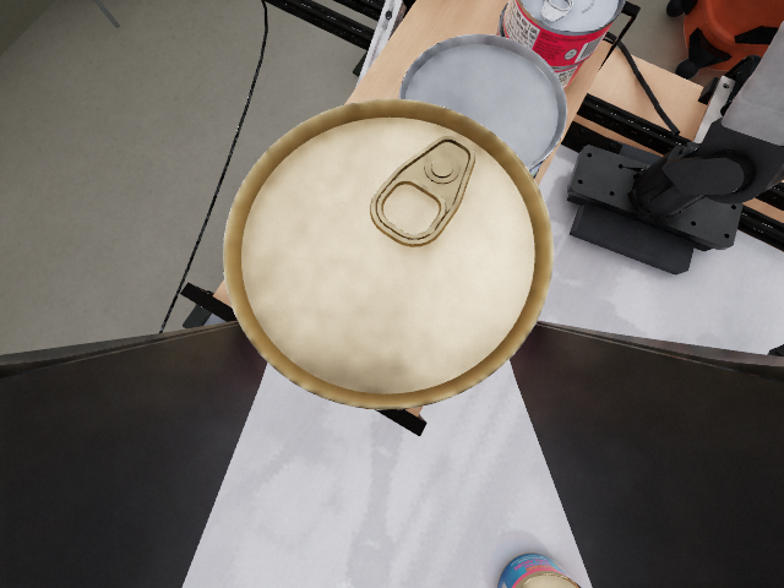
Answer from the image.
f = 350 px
(1) How far forward, along the gripper's axis, is the can at (x=560, y=48) from the tips of the jaws? No need to be exact.
Solution: around 10 inches
(2) The gripper needs to line up with the can at (x=560, y=48); what side-to-side move does that take? No need to be exact.
Solution: right: 5 inches
